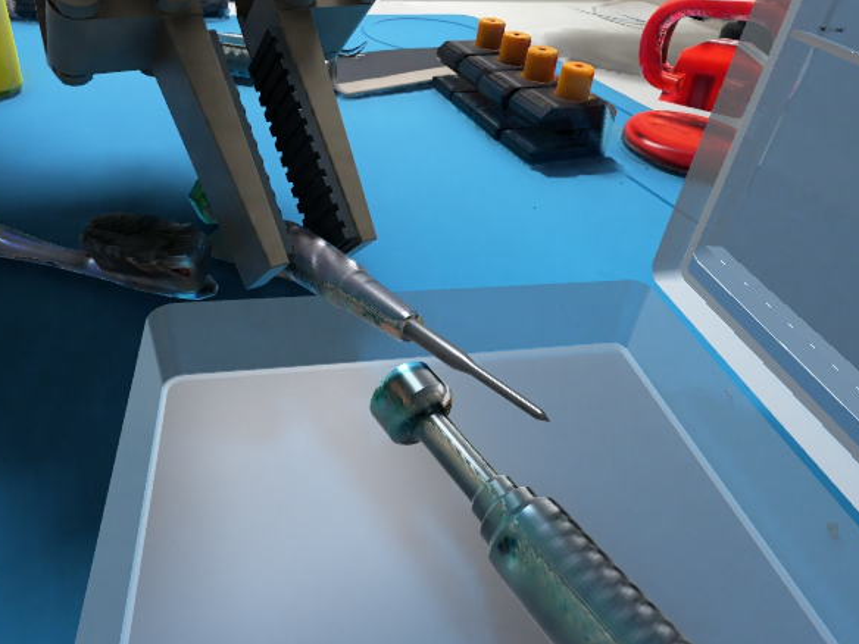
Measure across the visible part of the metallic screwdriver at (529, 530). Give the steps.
Real size ~ 1.4 cm
Edges: (492, 566), (558, 503)
Size in pixels = sqrt((558 - 492)**2 + (566 - 503)**2) = 91 px
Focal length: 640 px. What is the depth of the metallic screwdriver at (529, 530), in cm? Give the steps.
Depth = focal length * real size / size in pixels = 640 * 1.4 / 91 = 9.8 cm
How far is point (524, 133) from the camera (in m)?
0.266
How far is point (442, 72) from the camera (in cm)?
33.5
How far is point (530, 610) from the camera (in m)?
0.095
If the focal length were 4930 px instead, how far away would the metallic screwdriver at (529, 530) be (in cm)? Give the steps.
Depth = focal length * real size / size in pixels = 4930 * 1.4 / 91 = 75.8 cm
